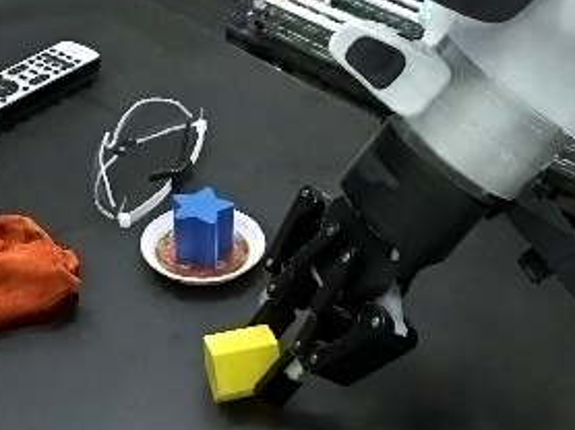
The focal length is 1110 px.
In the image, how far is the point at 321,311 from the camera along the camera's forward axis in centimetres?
62.2

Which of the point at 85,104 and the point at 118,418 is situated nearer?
the point at 118,418

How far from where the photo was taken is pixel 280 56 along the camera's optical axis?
1.12 meters

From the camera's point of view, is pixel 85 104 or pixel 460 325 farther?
pixel 85 104

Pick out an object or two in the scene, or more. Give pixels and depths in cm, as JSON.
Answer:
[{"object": "blue block", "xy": [203, 222], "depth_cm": 74.6}, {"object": "plate", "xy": [162, 244], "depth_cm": 78.6}, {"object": "yellow block", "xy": [238, 371], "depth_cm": 65.0}, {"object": "clear safety glasses", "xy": [139, 120], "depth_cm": 89.5}]

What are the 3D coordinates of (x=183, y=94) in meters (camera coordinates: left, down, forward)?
(0.092, -0.106, 0.970)

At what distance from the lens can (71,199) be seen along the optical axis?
83.8cm

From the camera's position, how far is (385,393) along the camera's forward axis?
26.94 inches

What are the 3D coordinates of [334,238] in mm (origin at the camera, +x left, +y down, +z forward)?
(-26, 13, 638)

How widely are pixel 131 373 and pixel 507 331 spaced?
9.60 inches

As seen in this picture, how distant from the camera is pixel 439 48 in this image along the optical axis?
1.930 ft

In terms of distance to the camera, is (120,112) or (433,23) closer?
(120,112)

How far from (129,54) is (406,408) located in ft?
1.61

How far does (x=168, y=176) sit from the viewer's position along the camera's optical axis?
0.83m

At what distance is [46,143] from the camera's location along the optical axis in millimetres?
900

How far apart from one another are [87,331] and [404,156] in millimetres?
255

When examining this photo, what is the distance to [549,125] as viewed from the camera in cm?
56.7

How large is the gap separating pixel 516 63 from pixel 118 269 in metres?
0.33
